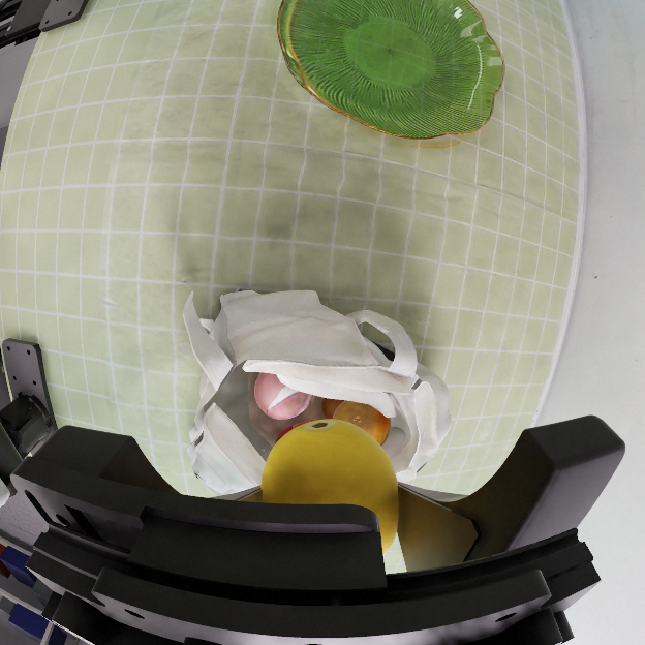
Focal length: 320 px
The depth of the pink ball at pixel (292,400) is 0.238 m.
From the spot at pixel (173,440) to the green plate at pixel (384,81) it is 0.448 m.
The scene depth at the spot at pixel (416,521) is 0.096 m.
In this photo, of the spot at pixel (358,435) and the green plate at pixel (384,81), the one closer to the camera is the spot at pixel (358,435).
The distance between the camera and the spot at pixel (173,440) comes out to 0.326 m.
The range from the camera to the spot at pixel (393,315) is 0.318 m.
